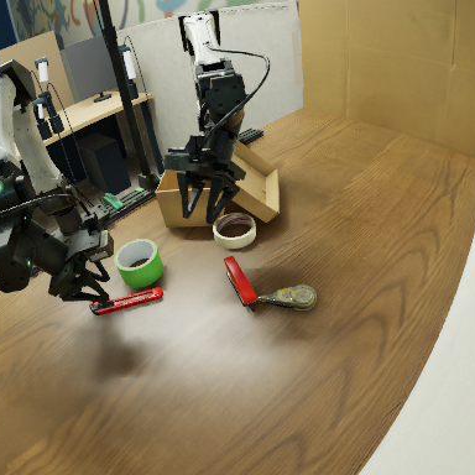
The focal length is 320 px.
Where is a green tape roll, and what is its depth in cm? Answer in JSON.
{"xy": [151, 270], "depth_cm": 58.8}
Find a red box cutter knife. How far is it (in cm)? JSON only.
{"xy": [140, 296], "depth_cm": 57.4}
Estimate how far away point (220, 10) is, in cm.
125.9
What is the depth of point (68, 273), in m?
0.429
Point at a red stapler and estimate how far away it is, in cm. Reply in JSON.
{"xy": [236, 282], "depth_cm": 53.0}
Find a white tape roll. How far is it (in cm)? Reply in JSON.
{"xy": [220, 222], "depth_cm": 69.2}
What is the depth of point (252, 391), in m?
0.413
